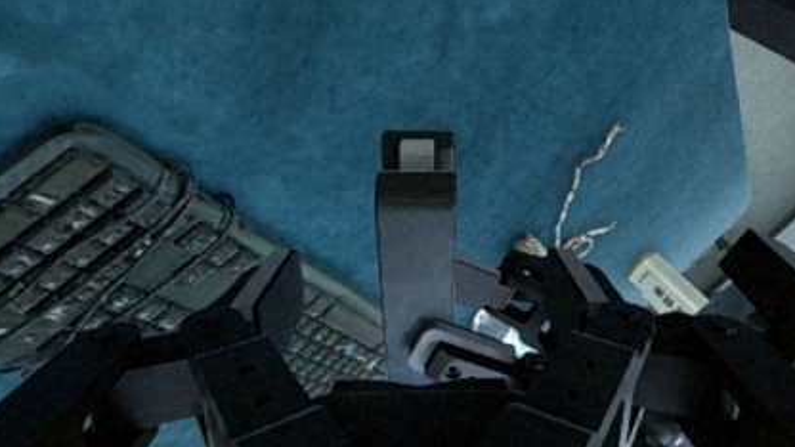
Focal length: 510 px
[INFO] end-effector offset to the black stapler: right 0.1 cm, down 1.8 cm, forward 2.3 cm
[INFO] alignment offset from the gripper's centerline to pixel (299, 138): left 8.2 cm, up 1.0 cm
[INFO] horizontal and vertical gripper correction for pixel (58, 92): left 16.9 cm, up 4.6 cm
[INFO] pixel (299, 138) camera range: 32.7 cm
